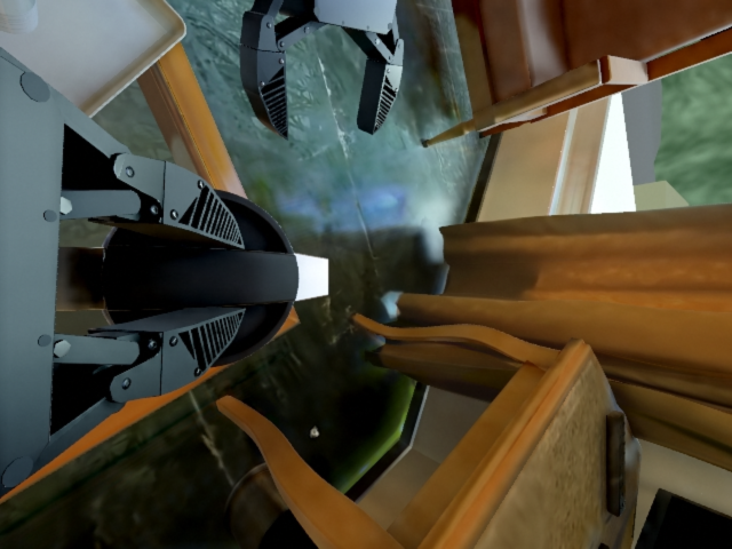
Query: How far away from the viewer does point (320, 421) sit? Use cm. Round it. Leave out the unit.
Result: 100
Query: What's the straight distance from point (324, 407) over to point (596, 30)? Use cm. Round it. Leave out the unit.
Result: 146
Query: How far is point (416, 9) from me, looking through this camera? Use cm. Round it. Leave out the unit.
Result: 129
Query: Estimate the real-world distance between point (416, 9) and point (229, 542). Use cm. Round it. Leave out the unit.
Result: 186
